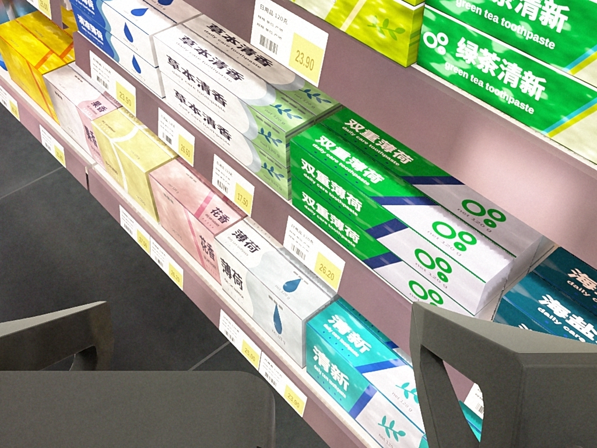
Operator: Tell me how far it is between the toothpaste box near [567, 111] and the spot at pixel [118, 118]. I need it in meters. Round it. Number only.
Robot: 0.76
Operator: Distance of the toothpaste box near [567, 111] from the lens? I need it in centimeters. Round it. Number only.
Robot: 36
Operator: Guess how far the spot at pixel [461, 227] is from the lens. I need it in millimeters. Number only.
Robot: 532
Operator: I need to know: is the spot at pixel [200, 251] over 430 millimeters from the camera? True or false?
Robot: True
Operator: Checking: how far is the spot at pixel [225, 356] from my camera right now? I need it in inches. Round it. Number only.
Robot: 41
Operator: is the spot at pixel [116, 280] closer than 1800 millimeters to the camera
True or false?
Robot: True
